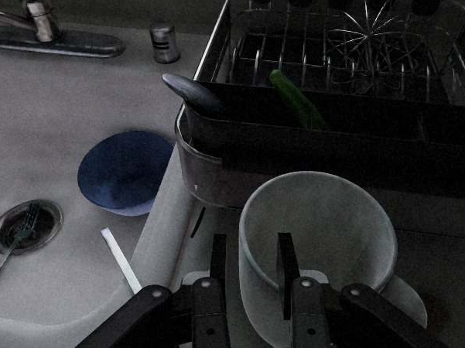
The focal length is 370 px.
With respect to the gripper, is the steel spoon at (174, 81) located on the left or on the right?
left

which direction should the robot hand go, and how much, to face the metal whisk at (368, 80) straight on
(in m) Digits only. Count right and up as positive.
(0.133, 0.066)

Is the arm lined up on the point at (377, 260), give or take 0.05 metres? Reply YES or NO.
NO

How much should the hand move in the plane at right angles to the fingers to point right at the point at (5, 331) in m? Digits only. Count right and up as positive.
(-0.204, -0.128)

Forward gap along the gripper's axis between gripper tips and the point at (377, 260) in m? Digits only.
0.038

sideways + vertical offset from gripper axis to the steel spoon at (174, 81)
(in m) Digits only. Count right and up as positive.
(-0.058, 0.075)

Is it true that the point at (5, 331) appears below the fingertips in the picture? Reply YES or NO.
YES

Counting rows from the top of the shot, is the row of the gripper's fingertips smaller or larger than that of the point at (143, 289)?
smaller

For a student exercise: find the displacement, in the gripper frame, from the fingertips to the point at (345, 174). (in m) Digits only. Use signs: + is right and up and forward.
(0.076, 0.008, 0.099)

